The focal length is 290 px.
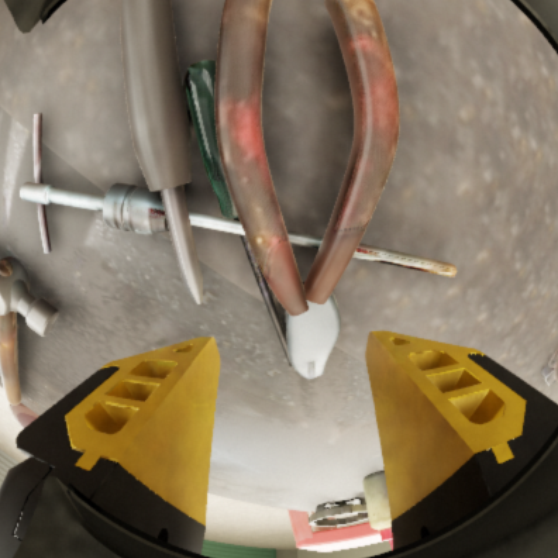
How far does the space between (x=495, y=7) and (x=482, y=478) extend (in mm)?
192

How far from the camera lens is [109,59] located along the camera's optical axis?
0.090 metres

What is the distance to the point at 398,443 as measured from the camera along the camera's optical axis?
2.61 inches

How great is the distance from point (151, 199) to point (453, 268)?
0.480 feet

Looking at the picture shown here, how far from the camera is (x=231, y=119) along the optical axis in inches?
3.14

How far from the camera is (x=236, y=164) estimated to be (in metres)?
0.087

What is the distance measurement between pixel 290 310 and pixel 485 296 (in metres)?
0.138

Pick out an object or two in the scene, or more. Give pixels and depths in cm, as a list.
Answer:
- grey round metal motor housing [321, 522]: 37.0 cm
- red handled pliers [248, 13]: 6.2 cm

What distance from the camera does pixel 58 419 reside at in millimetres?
44

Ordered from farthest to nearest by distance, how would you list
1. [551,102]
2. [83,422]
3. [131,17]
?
[551,102], [131,17], [83,422]

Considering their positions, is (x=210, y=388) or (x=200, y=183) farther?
(x=200, y=183)

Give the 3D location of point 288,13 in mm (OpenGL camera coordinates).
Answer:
(3, 110, -84)

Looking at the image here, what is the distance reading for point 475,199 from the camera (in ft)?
0.416

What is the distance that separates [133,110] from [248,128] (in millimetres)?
46

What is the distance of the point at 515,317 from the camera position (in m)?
0.173

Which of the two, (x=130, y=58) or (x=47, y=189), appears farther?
(x=47, y=189)

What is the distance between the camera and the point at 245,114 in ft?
0.260

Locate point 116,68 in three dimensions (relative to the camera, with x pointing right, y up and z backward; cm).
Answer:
(-7.7, 9.5, -9.3)
